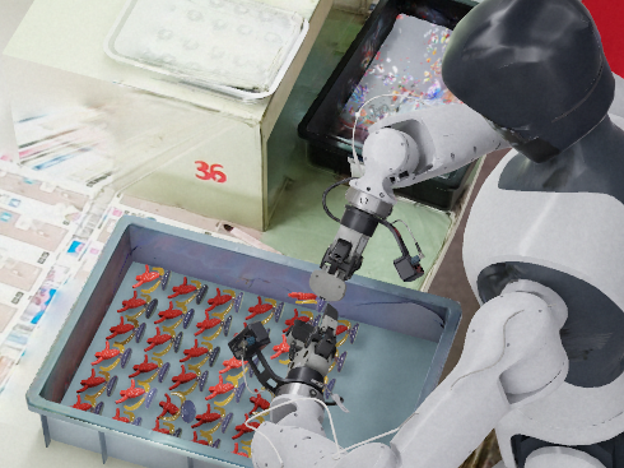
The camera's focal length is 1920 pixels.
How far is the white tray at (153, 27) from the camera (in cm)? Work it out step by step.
Physical size ≈ 31.2 cm
Edge pixels: (118, 14), (291, 61)
Apparent size = √((291 − 118)² + (61 − 14)²) = 179 px
Distance = focal length × physical size ÷ apparent size = 1920 × 31.2 ÷ 179 = 334.7 cm
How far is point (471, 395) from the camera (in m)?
2.52
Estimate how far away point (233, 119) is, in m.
3.20
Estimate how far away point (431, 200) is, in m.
3.43
